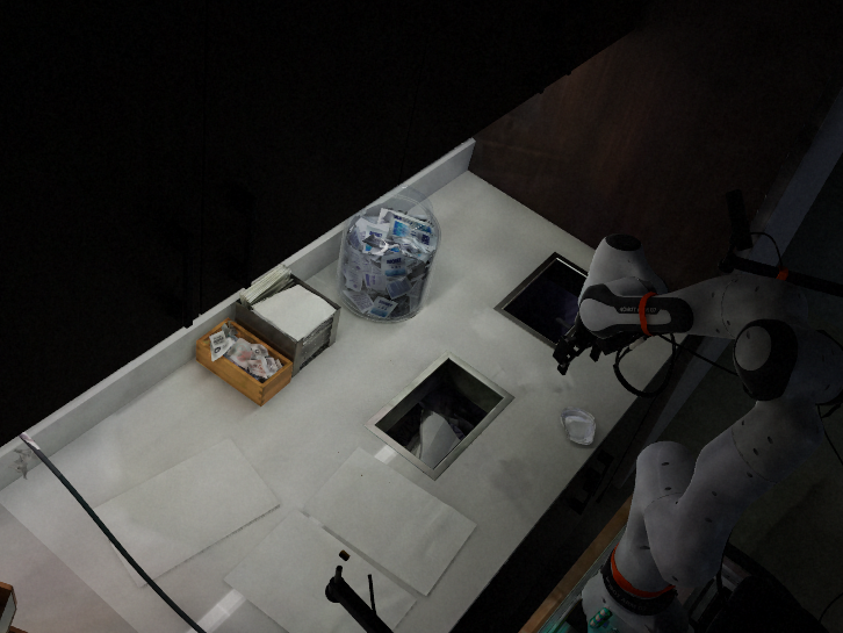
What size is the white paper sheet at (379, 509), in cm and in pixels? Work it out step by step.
Real size ≈ 27.8 cm
Edge pixels: (332, 476), (451, 560)
Size in the image = √((451 − 332)² + (560 − 476)²) = 146 px
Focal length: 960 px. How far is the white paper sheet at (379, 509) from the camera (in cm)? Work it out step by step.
Distance from the camera = focal length × real size ÷ size in the image = 960 × 27.8 ÷ 146 = 182.8 cm
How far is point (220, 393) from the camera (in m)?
1.915
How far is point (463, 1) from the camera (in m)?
1.392
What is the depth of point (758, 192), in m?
2.127
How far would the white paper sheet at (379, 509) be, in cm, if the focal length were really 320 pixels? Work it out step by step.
Distance from the camera = focal length × real size ÷ size in the image = 320 × 27.8 ÷ 146 = 60.9 cm
